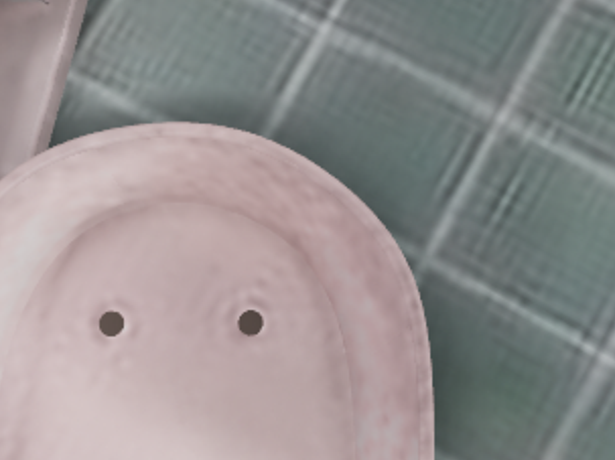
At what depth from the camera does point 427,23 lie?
18.0 cm

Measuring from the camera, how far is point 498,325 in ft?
0.56

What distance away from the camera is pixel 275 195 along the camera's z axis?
0.17m

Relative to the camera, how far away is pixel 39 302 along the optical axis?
0.593 ft

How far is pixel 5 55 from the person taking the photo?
183 mm

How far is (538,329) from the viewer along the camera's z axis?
16.9 cm

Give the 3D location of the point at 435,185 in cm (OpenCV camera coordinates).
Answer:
(3.1, -1.1, 17.6)

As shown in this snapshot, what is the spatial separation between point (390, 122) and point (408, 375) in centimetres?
6.2

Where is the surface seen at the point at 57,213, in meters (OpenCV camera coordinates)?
(-0.054, -0.004, 0.174)

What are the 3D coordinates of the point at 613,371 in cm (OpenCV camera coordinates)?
(7.1, 3.3, 16.6)

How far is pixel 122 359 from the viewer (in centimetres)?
17.7

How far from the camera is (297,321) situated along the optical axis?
17.3 cm

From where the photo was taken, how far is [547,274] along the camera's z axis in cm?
17.0
